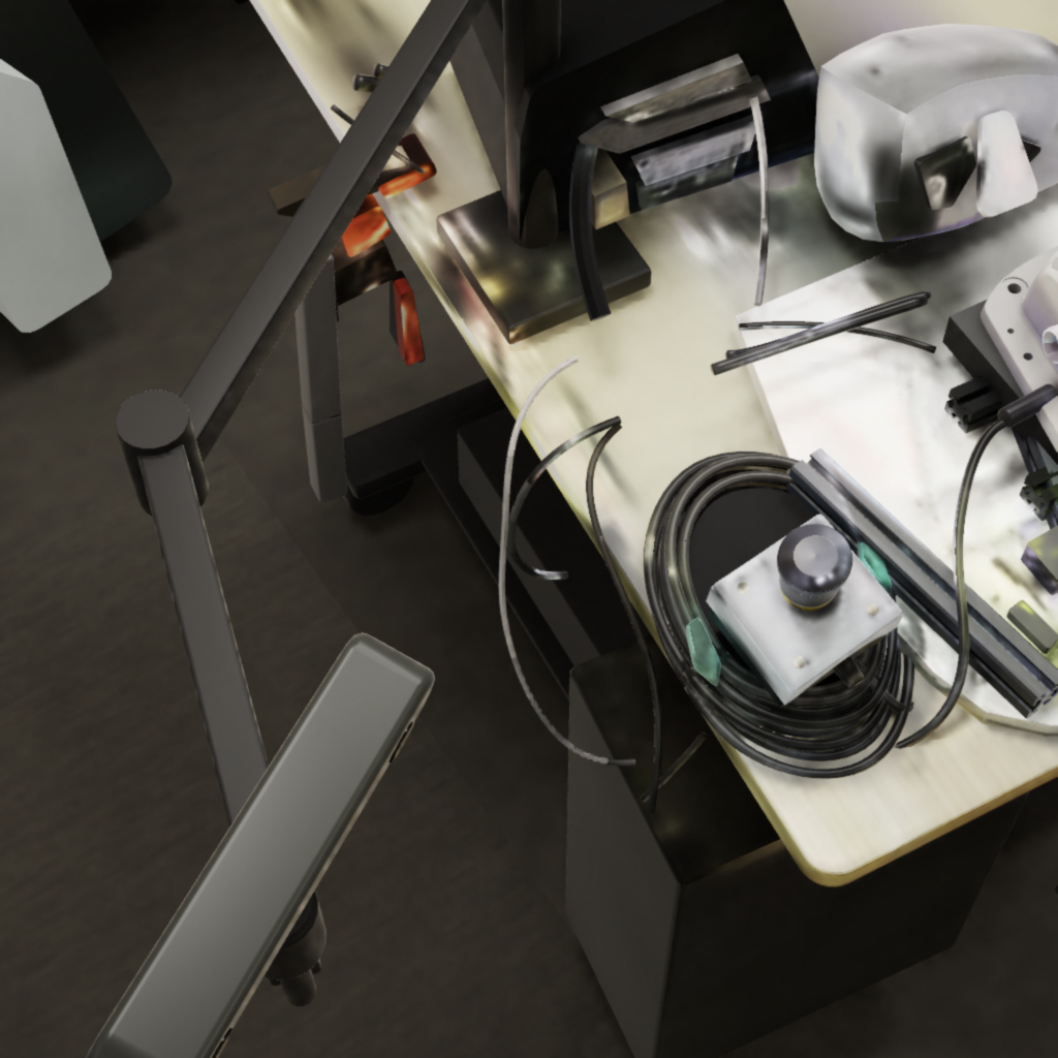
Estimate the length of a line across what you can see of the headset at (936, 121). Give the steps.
True size ≈ 13.7 cm
Endpoints: (936, 24), (936, 233)
Size in pixels = 233 - 24 = 209 px
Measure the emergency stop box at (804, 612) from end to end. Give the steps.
True size ≈ 9.5 cm
Endpoints: (759, 553), (858, 682)
Size in pixels = sqrt((858 - 759)^2 + (682 - 553)^2) = 163 px
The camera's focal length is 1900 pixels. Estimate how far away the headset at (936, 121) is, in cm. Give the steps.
Depth = focal length * true size / size in pixels = 1900 * 13.7 / 209 = 124.5 cm
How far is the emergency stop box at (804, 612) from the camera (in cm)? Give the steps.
Depth = focal length * true size / size in pixels = 1900 * 9.5 / 163 = 110.7 cm
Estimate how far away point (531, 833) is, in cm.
193.6
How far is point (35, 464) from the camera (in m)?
2.189
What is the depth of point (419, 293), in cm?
233.1
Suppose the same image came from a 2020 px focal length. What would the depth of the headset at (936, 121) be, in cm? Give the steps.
Depth = focal length * true size / size in pixels = 2020 * 13.7 / 209 = 132.4 cm
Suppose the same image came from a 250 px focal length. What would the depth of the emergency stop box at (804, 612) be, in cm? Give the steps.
Depth = focal length * true size / size in pixels = 250 * 9.5 / 163 = 14.6 cm
